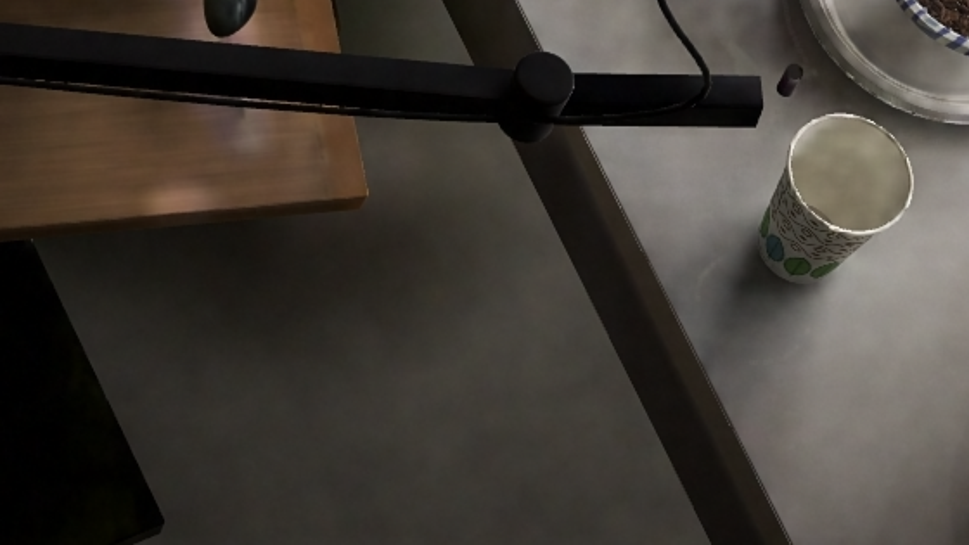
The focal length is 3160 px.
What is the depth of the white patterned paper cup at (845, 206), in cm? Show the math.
Actual span ~ 8.3 cm
Edges: (778, 181), (892, 224)
Span in pixels = sqrt((892 - 778)**2 + (224 - 181)**2) = 122 px
Depth = focal length * actual span / span in pixels = 3160 * 8.3 / 122 = 215.0 cm
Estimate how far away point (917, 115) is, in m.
2.257
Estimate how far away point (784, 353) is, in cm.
215.8
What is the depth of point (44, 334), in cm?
279.1
